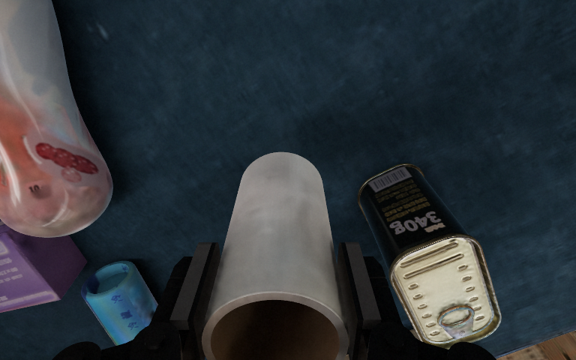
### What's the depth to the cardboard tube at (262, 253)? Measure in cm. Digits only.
11.1

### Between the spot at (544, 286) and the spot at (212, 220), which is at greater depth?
spot at (544, 286)

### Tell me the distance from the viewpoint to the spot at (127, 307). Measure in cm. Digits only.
28.1

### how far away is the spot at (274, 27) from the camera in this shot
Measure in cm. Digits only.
22.0

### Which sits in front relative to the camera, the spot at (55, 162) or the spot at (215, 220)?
spot at (55, 162)

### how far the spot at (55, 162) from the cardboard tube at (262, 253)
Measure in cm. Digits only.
16.1

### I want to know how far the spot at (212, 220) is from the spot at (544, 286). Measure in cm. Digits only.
32.7

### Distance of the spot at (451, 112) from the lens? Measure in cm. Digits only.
25.1

